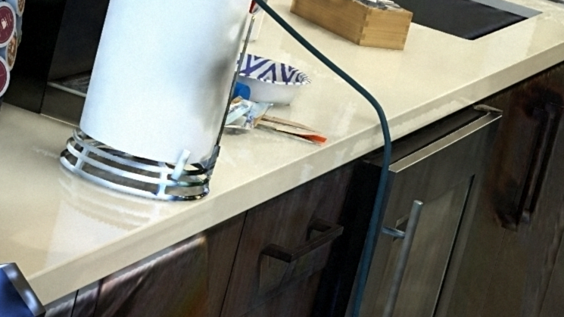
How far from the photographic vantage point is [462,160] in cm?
398.7

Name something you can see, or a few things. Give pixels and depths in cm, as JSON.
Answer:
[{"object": "paper towel holder", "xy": [166, 168], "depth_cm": 294.0}, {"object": "wooden box", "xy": [368, 30], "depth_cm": 411.9}, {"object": "dark blue tube", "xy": [363, 274], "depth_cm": 363.1}]

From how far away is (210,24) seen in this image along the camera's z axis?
9.552 feet

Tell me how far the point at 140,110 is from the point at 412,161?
0.841 meters

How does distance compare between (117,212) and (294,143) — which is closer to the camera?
(117,212)

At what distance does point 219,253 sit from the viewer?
10.289 ft

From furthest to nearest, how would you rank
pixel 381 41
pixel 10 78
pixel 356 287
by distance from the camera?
pixel 381 41
pixel 356 287
pixel 10 78

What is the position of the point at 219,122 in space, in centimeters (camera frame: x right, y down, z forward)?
(-6.8, -3.9, 299.4)

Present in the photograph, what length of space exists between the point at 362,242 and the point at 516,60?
0.799 m

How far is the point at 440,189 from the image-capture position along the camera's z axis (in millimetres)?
3900

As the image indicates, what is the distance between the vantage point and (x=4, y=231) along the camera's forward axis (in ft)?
8.767

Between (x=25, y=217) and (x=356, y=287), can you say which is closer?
(x=25, y=217)

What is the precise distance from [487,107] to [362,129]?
647 mm

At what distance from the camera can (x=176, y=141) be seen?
293.3cm

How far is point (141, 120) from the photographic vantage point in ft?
9.586

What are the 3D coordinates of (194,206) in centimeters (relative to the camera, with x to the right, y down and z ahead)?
(-9.4, 5.1, 296.2)

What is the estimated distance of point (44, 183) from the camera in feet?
9.470

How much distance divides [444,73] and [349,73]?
0.761 feet
